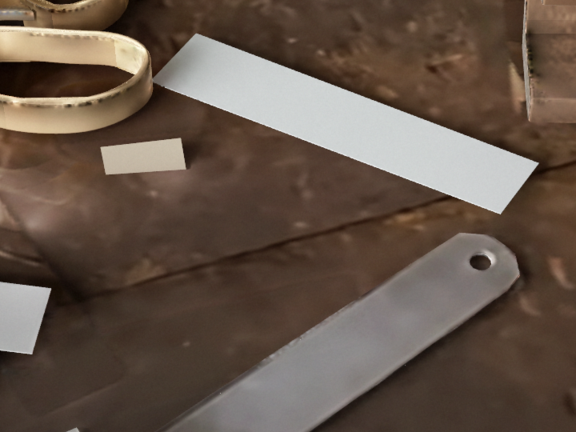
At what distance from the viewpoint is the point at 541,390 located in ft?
1.48

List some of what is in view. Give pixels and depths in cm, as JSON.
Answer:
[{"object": "scissors", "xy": [81, 23], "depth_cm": 54.5}, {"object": "steel ruler", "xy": [262, 414], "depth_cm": 44.6}, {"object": "small beige offcut", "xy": [118, 159], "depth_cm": 50.9}, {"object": "light grey strip", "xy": [479, 174], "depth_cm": 50.2}]

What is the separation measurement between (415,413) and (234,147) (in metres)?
0.11

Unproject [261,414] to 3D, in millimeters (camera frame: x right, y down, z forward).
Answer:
(-7, 50, 446)

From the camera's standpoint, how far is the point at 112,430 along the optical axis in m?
0.45

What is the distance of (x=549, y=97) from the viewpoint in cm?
51.5

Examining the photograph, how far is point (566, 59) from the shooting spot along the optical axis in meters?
0.53

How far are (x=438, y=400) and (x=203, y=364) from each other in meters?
0.06

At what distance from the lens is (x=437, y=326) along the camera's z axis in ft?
1.52

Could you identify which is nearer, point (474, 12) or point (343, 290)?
point (343, 290)

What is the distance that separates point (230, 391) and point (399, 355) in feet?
0.15

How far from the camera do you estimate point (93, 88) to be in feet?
1.75

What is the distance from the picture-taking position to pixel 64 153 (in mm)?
516

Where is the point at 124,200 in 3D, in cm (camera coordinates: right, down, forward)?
(-4.7, -0.4, 50.2)

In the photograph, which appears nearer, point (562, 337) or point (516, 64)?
point (562, 337)

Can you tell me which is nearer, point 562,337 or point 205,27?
point 562,337

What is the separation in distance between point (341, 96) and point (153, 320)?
0.325 ft

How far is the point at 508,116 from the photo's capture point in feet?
1.72
